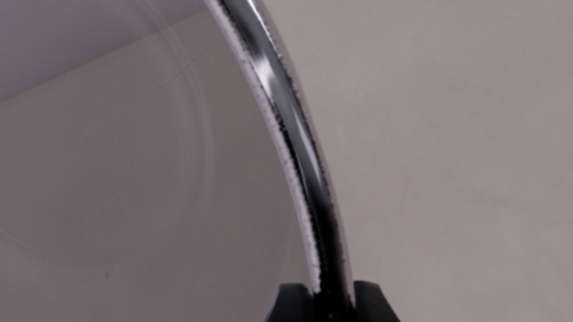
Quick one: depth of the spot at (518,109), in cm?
26.1
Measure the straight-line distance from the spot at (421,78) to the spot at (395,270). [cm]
8.0
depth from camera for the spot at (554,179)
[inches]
9.6
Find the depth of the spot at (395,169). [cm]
27.7
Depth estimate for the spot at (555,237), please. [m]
0.235
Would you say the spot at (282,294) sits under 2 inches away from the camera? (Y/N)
N
